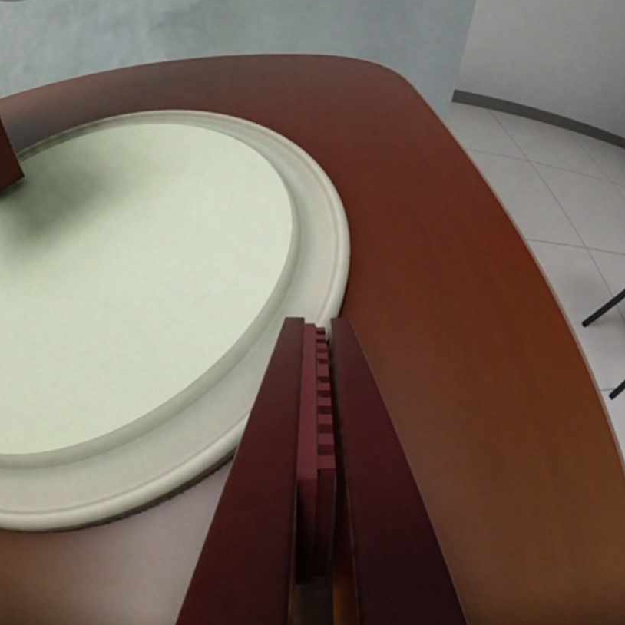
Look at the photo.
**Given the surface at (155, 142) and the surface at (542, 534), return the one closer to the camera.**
The surface at (542, 534)

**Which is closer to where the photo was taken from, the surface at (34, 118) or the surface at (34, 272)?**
The surface at (34, 272)

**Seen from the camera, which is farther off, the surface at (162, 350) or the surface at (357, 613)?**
The surface at (162, 350)

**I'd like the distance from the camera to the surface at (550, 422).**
Around 9.0 centimeters

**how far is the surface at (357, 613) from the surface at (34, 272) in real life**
Around 12.2 centimeters

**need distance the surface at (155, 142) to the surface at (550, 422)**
Around 16.8 centimeters

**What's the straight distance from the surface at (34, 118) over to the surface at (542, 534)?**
Around 29.8 centimeters

